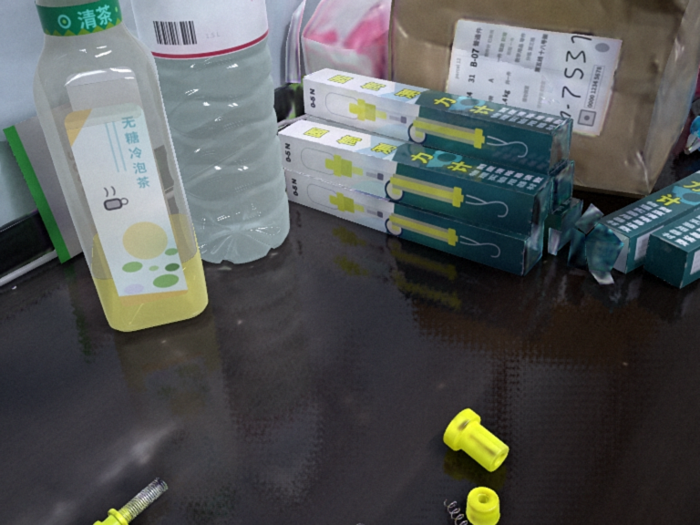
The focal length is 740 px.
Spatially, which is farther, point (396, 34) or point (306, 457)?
point (396, 34)

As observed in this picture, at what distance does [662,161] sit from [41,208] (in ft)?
1.584

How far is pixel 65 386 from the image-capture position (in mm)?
457

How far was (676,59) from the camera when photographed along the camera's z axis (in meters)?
0.567

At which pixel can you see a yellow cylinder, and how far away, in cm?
(488, 510), 34.7 cm

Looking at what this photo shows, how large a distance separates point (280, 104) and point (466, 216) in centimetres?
30.5

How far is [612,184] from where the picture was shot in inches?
21.96

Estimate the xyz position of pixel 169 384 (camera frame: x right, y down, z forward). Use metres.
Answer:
(-0.111, 0.075, 0.452)

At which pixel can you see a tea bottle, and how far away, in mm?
(71, 81), 400 mm

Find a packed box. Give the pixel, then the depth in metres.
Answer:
[455, 176], 0.521 metres

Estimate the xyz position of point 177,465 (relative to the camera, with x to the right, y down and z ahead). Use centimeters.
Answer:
(-9.3, 10.9, 39.9)

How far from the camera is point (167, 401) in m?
0.440

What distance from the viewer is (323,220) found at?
0.604 meters

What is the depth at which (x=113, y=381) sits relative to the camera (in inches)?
18.03

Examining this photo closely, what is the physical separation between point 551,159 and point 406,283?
0.434ft

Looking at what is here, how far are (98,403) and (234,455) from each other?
99 millimetres

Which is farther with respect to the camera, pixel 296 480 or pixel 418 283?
pixel 418 283

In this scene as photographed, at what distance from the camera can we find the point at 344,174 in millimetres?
578

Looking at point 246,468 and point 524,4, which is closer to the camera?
point 246,468

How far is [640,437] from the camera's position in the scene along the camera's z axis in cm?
39.4
